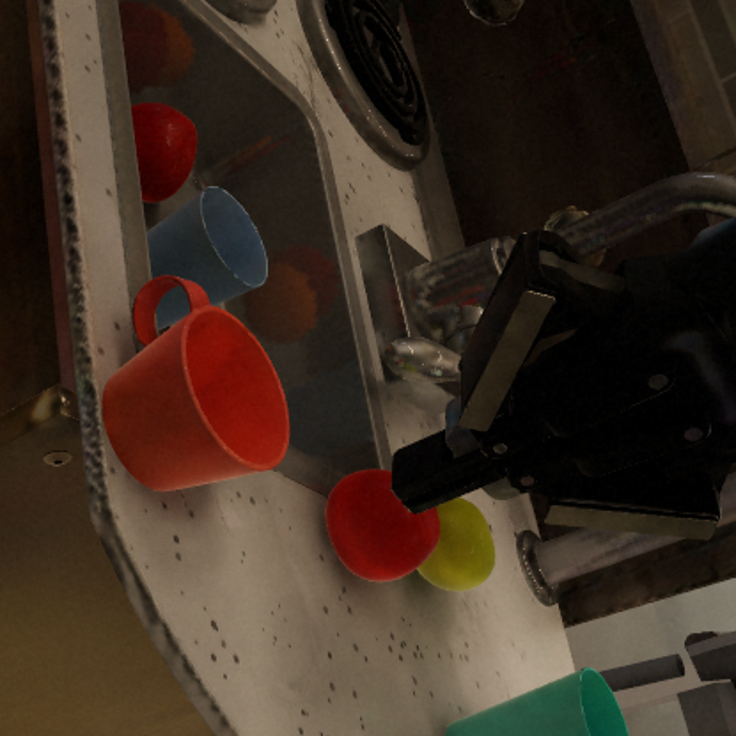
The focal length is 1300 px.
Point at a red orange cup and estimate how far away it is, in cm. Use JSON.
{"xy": [181, 376], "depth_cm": 40.9}
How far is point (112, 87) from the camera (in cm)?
52.3
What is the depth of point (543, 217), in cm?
81.0
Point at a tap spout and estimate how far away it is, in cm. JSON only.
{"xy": [584, 234], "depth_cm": 62.5}
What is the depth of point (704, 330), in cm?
39.5
